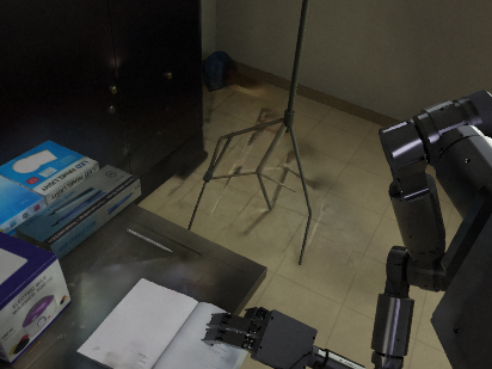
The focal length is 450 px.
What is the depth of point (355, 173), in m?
2.643
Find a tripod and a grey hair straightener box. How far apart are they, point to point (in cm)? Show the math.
Tripod: at (288, 114), depth ≈ 167.3 cm
Grey hair straightener box: at (86, 204), depth ≈ 110.5 cm
Gap across the image ≈ 58.0 cm
Depth gap = 167.3 - 110.5 = 56.8 cm
Straight-line distance = √(gap across the image² + depth gap²) = √(58.0² + 56.8²) = 81.2 cm
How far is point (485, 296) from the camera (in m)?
0.467
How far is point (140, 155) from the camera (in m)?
2.031
